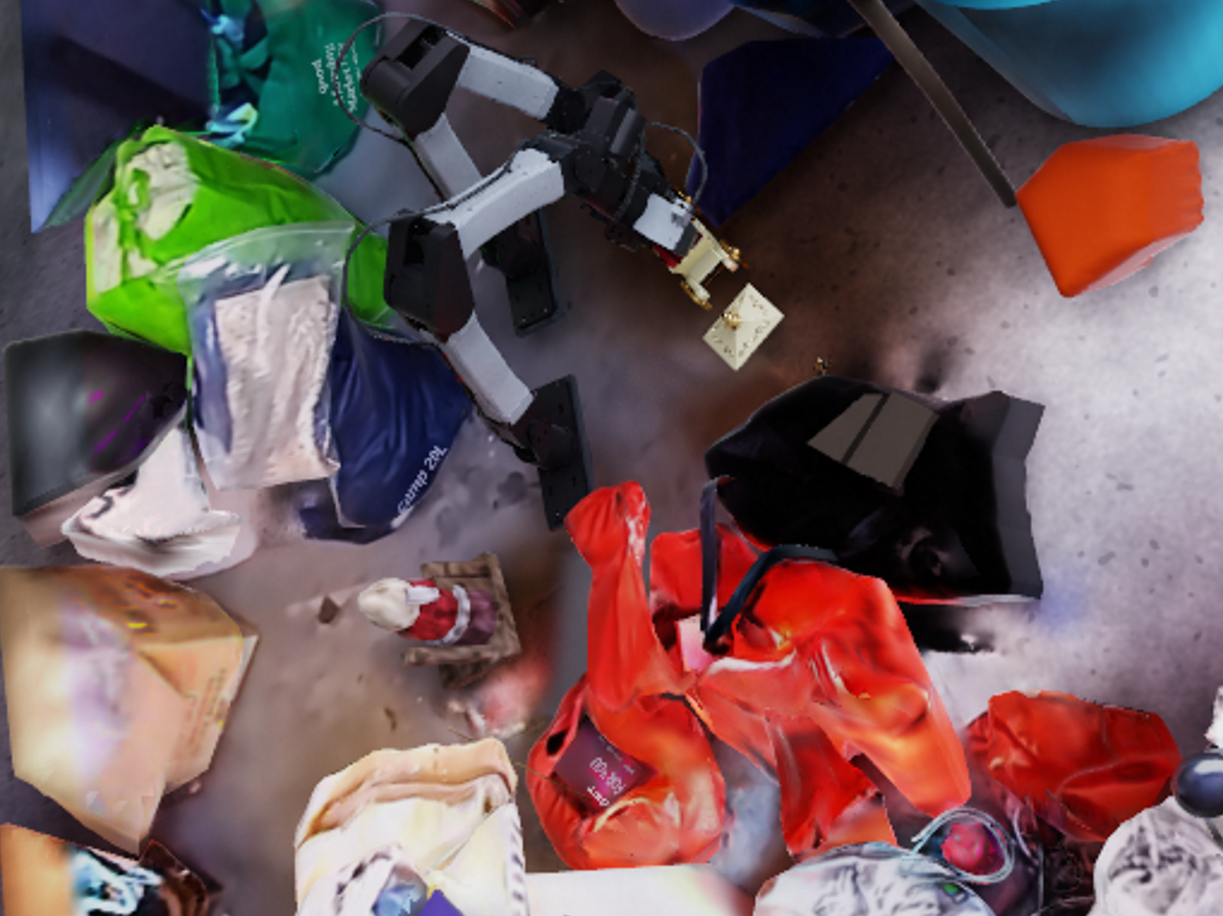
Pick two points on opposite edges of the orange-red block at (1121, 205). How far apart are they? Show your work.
Physical size ≈ 16.3 cm
Edge pixels: (1091, 139), (1148, 264)
Size in the image = √((1148 - 1091)² + (264 - 139)²) = 137 px
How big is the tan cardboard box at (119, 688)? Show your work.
Physical size ≈ 45.3 cm
Edge pixels: (119, 566), (119, 848)
Size in the image = 848 - 566 = 282 px
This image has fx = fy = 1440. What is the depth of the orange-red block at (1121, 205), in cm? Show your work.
Depth = focal length × physical size / size in the image = 1440 × 16.3 / 137 = 171.3 cm
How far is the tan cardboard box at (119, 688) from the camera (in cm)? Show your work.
Depth = focal length × physical size / size in the image = 1440 × 45.3 / 282 = 231.3 cm
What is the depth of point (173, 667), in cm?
229.3
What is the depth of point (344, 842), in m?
1.401
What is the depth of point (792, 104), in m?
1.926
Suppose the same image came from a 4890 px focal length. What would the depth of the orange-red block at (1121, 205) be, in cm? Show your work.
Depth = focal length × physical size / size in the image = 4890 × 16.3 / 137 = 581.8 cm
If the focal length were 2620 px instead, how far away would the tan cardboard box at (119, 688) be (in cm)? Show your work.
Depth = focal length × physical size / size in the image = 2620 × 45.3 / 282 = 420.9 cm
